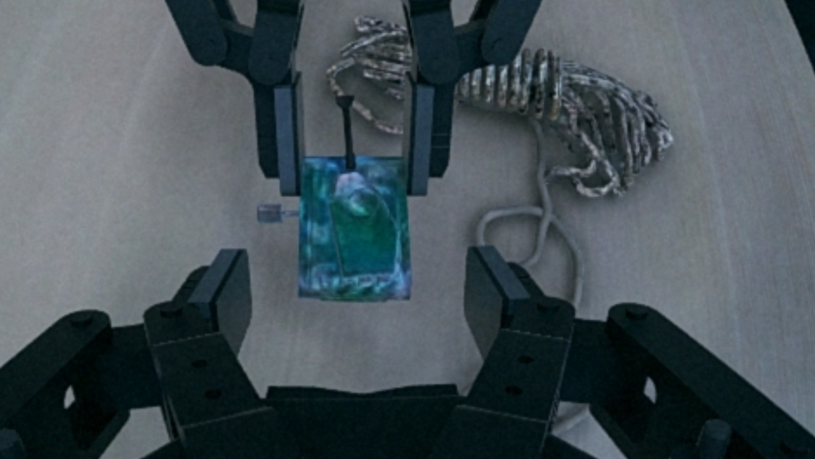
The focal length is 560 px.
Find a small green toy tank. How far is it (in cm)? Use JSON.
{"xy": [365, 206], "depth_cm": 16.4}
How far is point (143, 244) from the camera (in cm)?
29.1
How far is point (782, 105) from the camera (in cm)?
32.5
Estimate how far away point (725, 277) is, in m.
0.273
